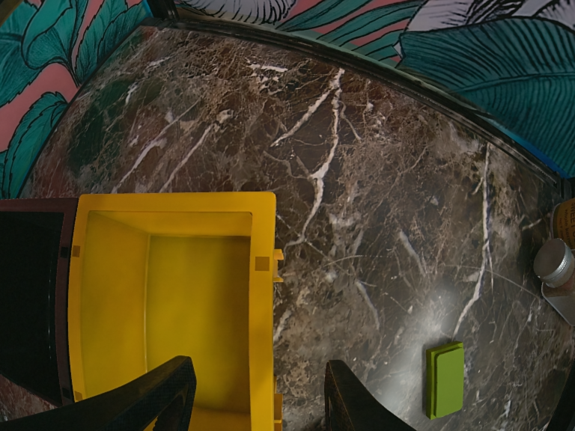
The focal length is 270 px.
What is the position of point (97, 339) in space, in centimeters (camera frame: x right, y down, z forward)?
(-11.5, 7.5, 12.4)

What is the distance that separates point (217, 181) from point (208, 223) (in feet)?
0.23

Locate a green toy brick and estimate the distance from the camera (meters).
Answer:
(440, 402), 0.153 meters

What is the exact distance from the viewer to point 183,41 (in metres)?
0.26

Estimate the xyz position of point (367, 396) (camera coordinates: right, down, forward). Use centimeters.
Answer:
(1.9, 4.3, 5.2)

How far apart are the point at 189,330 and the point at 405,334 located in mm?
166

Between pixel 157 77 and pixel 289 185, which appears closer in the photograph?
pixel 289 185

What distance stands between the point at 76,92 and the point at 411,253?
0.45m

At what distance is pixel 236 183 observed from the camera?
215 millimetres

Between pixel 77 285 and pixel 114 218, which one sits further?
pixel 114 218

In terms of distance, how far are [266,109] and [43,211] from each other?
0.20 metres

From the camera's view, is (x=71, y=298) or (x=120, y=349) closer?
(x=71, y=298)

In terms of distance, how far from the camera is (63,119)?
240mm

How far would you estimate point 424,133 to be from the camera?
0.23 meters

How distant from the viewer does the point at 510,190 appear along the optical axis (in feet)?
0.69

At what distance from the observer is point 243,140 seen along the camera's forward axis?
8.84 inches

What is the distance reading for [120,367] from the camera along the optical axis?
0.14 m

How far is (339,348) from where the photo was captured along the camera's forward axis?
0.597 ft
